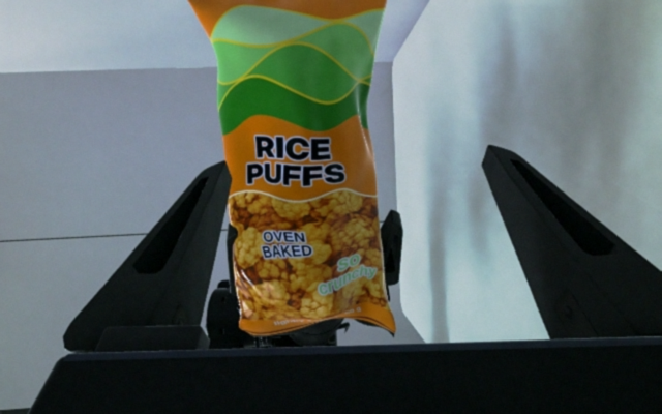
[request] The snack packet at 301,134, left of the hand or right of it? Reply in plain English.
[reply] The snack packet is positioned to the gripper's left.
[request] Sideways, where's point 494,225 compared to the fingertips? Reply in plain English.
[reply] For the fingers to line up with point 494,225, the hand should shift 17.4 cm to the right.
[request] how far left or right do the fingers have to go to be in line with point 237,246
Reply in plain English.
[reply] Measured sideways from the fingers, the position of point 237,246 is 6.0 cm to the left.
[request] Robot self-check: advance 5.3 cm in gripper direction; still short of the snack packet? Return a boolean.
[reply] false
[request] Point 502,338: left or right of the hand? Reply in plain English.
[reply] In the photo, point 502,338 is found to the right of the gripper.
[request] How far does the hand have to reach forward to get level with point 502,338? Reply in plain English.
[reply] The gripper's remaining advance to be level with point 502,338 is 7.2 cm.
